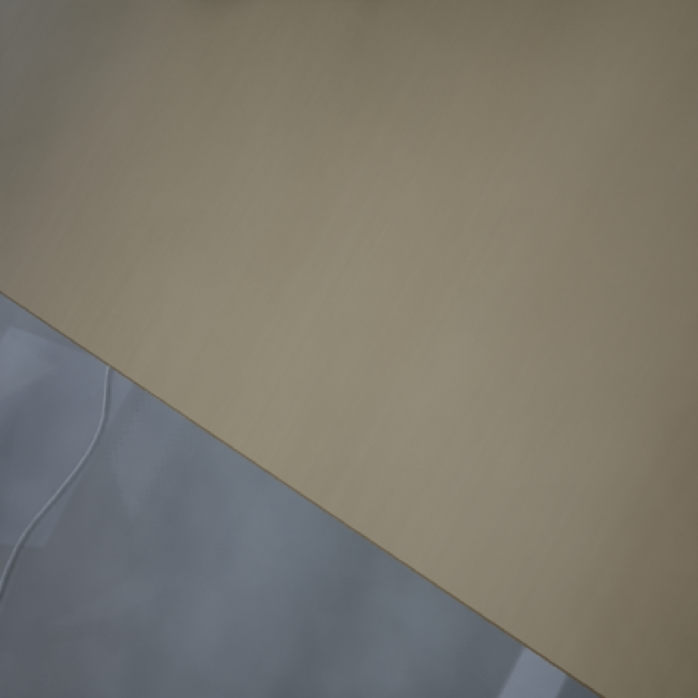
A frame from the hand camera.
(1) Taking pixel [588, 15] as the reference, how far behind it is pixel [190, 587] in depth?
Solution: ~857 mm
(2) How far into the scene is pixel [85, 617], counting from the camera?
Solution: ~1177 mm
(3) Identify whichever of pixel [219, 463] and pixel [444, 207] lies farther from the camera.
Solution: pixel [219, 463]
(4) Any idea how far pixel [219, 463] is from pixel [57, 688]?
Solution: ~388 mm
